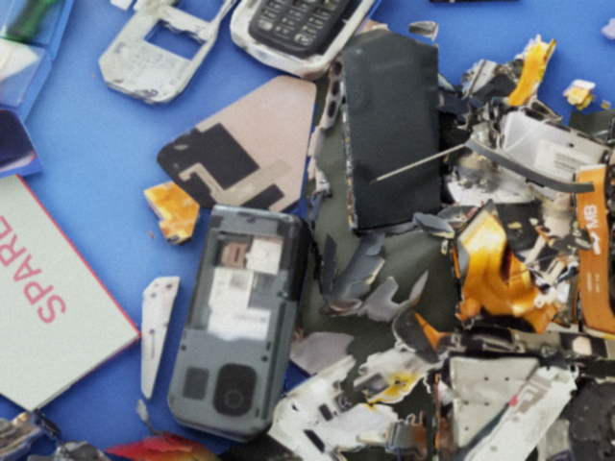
What depth would a depth sensor at the camera report for the surface at (568,224)?
A) 0.454 m
B) 0.899 m

A

Are the camera and the dark scrap located at (375,288) separated by more than 0.6 m?
A) Yes
B) No

B

Tell me the distance between the camera and the long white strip located at (154,300).
A) 0.757 m
B) 0.496 m

B

